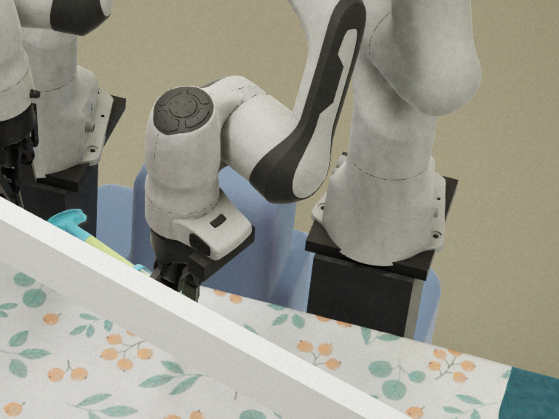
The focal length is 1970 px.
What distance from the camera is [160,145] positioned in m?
2.225

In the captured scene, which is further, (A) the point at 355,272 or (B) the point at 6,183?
(A) the point at 355,272

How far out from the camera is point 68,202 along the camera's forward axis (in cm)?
276.1

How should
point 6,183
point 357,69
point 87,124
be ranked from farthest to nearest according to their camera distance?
point 87,124, point 357,69, point 6,183

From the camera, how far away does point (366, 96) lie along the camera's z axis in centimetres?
253.7

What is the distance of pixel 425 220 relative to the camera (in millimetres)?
2648

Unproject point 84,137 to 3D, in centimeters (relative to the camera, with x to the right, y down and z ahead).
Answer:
(-27.3, -10.0, 274.1)

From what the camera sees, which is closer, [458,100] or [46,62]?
[458,100]

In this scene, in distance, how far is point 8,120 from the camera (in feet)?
7.535

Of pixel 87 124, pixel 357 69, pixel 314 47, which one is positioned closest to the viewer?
pixel 314 47

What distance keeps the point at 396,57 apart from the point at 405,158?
0.186 meters

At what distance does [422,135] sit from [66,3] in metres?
0.544

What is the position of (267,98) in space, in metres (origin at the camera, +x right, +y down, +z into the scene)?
(-0.014, -0.129, 2.294)

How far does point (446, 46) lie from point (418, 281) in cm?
45.6

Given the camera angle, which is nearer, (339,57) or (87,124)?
(339,57)

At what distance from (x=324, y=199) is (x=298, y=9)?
0.571 meters

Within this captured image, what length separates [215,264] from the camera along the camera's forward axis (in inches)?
91.07

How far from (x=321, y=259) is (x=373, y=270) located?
73 mm

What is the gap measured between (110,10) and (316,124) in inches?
10.98

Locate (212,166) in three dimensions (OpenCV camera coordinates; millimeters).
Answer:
(-77, -50, 2257)

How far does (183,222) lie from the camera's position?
2.292 m

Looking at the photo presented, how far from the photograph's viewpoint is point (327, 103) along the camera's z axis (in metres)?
2.232

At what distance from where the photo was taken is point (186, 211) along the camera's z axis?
2.286m
